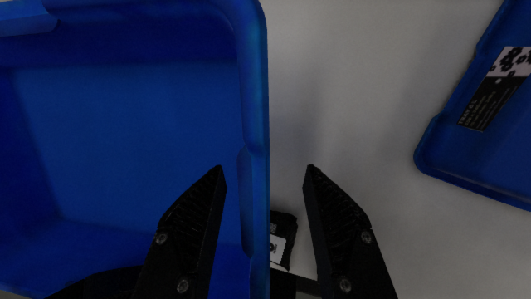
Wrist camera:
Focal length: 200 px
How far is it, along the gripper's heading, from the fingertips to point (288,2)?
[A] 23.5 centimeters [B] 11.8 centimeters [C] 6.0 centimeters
[A] 23.5 centimeters
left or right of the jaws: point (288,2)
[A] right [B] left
[A] right
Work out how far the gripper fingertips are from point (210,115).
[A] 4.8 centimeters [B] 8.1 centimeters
[B] 8.1 centimeters
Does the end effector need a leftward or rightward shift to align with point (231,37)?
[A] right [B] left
[B] left
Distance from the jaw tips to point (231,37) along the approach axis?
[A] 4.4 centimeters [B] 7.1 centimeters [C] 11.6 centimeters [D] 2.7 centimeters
[A] 4.4 centimeters
